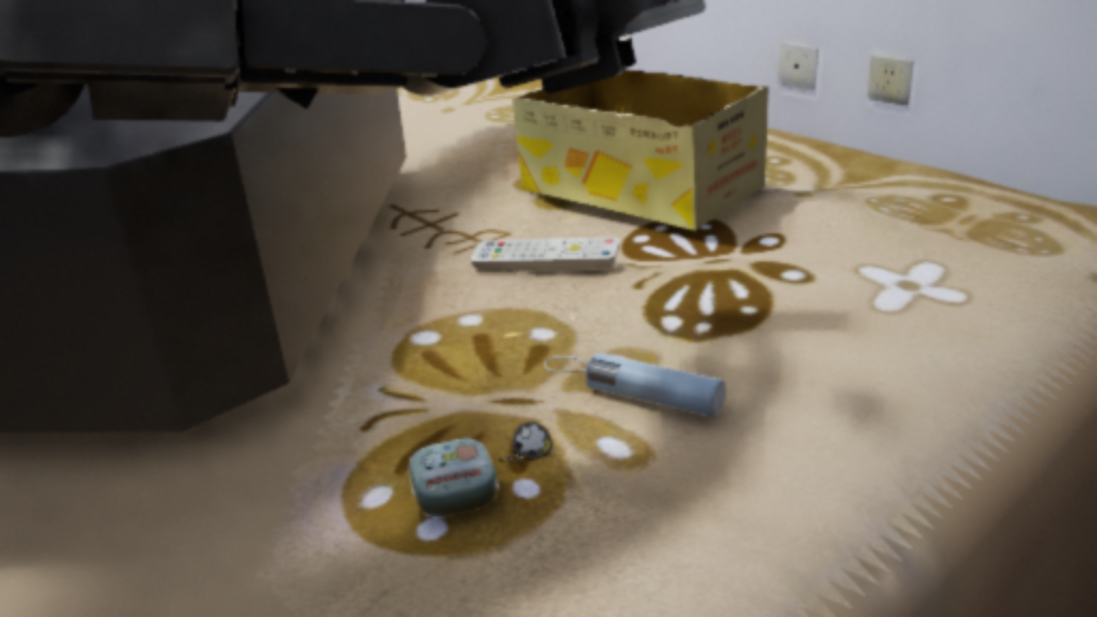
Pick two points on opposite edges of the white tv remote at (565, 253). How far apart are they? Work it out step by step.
True span ≈ 15.1 cm
Edge pixels: (471, 256), (618, 252)
Apparent span = √((618 - 471)² + (256 - 252)²) = 147 px
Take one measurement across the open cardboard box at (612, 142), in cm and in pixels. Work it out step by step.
True span ≈ 28.1 cm
Edge pixels: (516, 131), (766, 162)
Apparent span = √((766 - 516)² + (162 - 131)²) = 252 px
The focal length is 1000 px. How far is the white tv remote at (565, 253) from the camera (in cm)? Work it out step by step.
Depth = focal length · true span / apparent span = 1000 · 15.1 / 147 = 102.7 cm
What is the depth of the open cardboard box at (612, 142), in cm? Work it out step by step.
Depth = focal length · true span / apparent span = 1000 · 28.1 / 252 = 111.5 cm
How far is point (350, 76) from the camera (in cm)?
60.3
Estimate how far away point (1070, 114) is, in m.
1.756
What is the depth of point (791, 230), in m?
1.030
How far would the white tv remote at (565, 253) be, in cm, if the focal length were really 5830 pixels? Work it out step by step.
Depth = focal length · true span / apparent span = 5830 · 15.1 / 147 = 598.9 cm
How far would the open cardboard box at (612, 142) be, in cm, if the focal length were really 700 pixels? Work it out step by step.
Depth = focal length · true span / apparent span = 700 · 28.1 / 252 = 78.1 cm
